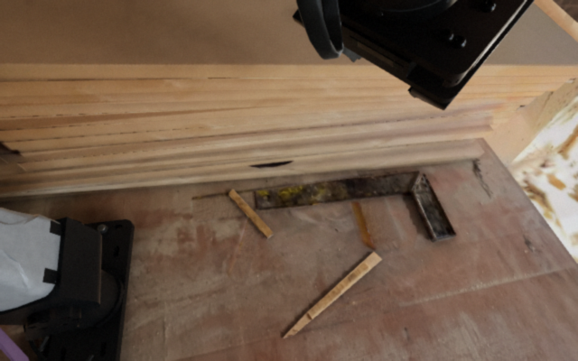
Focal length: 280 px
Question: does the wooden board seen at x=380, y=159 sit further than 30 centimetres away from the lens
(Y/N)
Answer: Y.

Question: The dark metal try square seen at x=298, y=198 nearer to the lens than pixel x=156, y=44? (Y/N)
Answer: N.

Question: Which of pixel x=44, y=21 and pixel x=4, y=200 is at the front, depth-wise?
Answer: pixel x=44, y=21

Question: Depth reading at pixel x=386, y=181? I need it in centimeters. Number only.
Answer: 49.7

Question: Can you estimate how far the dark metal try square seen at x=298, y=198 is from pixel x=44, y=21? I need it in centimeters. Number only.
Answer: 38.0

